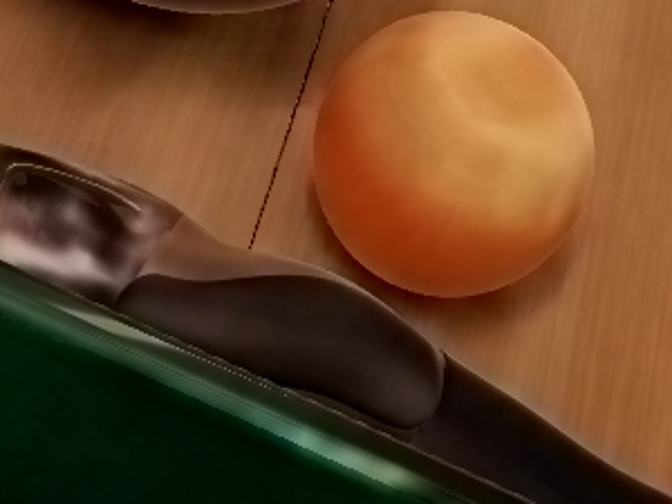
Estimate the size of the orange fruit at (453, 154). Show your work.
Actual span ≈ 7.3 cm
Edge pixels: (453, 11), (453, 297)
Apparent span = 297 − 11 = 286 px
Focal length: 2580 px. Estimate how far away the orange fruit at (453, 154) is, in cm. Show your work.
Depth = focal length × actual span / apparent span = 2580 × 7.3 / 286 = 65.9 cm
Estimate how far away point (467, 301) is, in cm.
68.2
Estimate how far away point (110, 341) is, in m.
0.531
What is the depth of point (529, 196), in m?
0.641
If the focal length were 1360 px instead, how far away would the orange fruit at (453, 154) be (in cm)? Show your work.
Depth = focal length × actual span / apparent span = 1360 × 7.3 / 286 = 34.7 cm
